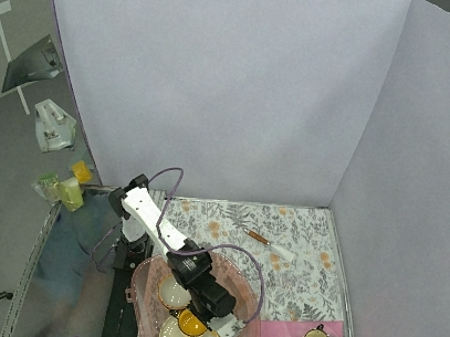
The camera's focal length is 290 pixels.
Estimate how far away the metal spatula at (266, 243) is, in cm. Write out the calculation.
Physical size ≈ 22.5 cm
Opposite edges: (243, 229), (292, 259)
Size in pixels = √((292 - 243)² + (259 - 229)²) = 57 px
Distance = focal length × physical size / size in pixels = 290 × 22.5 / 57 = 114.5 cm
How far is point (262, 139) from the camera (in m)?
1.029
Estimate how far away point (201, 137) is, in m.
1.039
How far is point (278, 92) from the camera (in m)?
0.882
